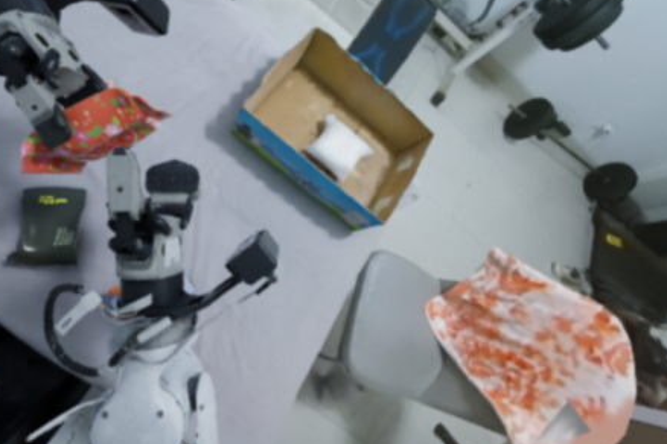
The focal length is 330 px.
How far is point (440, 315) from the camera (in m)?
1.119
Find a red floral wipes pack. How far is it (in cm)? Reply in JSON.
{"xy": [107, 123], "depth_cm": 28.0}
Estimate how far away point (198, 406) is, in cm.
30.1
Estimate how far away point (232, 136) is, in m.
0.659
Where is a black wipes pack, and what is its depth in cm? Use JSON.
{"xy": [41, 219], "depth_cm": 48.9}
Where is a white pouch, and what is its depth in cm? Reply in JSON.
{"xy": [338, 148], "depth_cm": 68.1}
